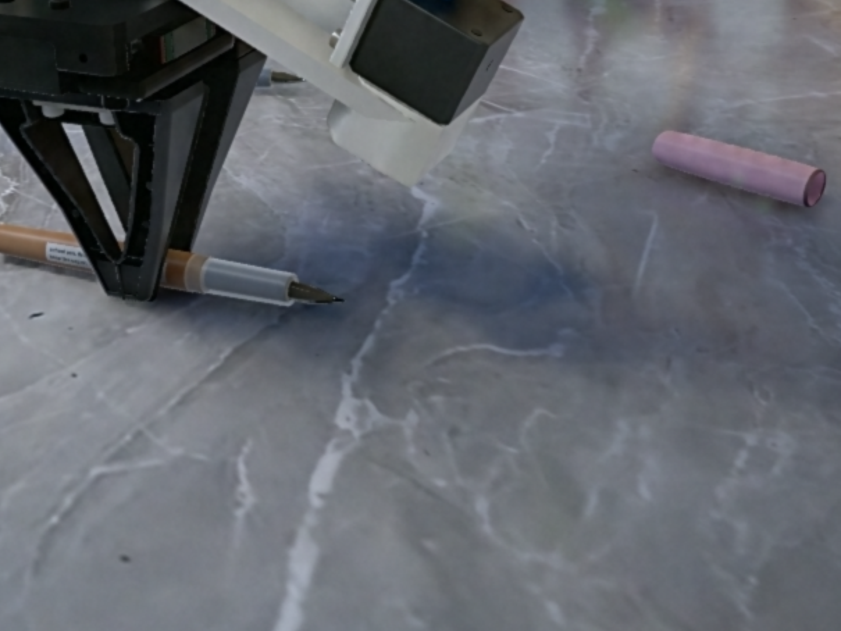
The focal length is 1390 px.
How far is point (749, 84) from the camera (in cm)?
58.4
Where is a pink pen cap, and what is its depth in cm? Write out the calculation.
Pixel: (772, 173)
Edge pixels: (653, 143), (824, 190)
Apparent span = sqrt((824 - 653)^2 + (190 - 143)^2) = 177 px
True span: about 6.0 cm
Depth = focal length * true span / apparent span = 1390 * 6.0 / 177 = 47.1 cm
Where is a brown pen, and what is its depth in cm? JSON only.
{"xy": [285, 291], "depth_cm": 41.1}
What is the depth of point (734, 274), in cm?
42.8
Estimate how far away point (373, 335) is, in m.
0.405
